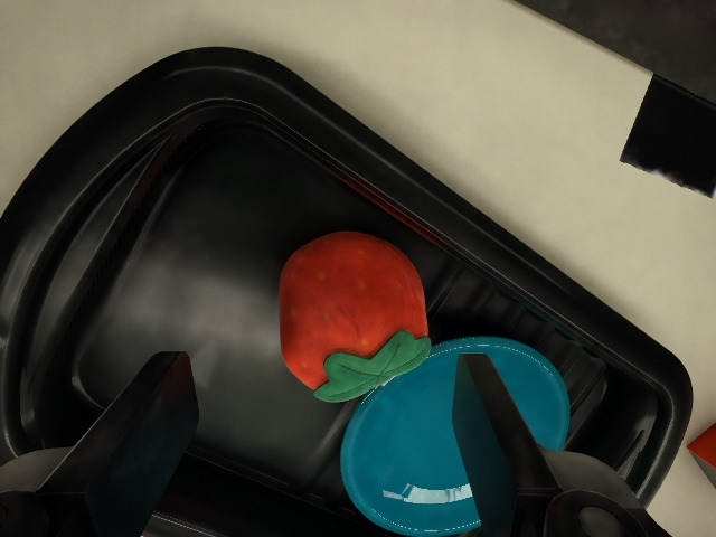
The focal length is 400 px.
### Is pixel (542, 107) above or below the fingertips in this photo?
above

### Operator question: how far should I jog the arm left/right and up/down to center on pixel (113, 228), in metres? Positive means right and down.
-0.062, -0.029

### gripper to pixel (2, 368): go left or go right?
left

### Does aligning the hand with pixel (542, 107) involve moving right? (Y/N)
Y

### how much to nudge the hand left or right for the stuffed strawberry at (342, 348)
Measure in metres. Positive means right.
0.004

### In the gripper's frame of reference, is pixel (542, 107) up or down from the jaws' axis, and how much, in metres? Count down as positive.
-0.062

